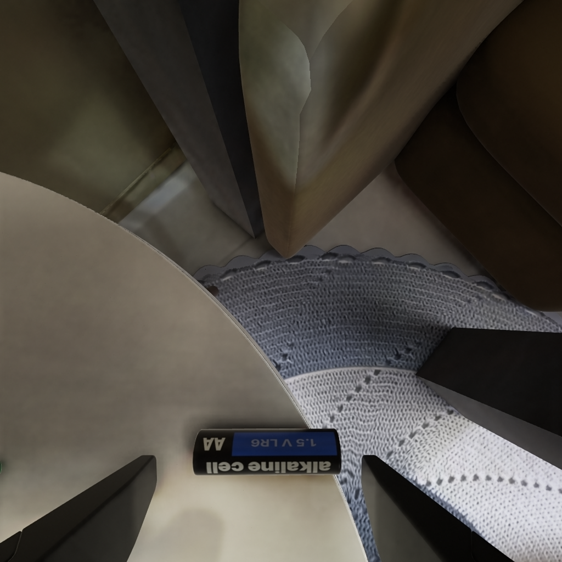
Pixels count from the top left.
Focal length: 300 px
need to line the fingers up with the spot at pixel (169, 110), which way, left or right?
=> left
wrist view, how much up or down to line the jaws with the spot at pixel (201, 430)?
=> 0.5 cm up
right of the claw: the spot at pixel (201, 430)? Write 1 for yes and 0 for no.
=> 0
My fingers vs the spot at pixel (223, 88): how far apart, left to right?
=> 4.4 cm left
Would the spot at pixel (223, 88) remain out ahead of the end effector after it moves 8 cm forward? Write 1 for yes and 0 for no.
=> 1
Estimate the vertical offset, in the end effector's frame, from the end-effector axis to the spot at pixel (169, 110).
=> 25.1 cm up
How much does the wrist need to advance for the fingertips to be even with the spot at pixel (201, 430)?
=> 1.3 cm
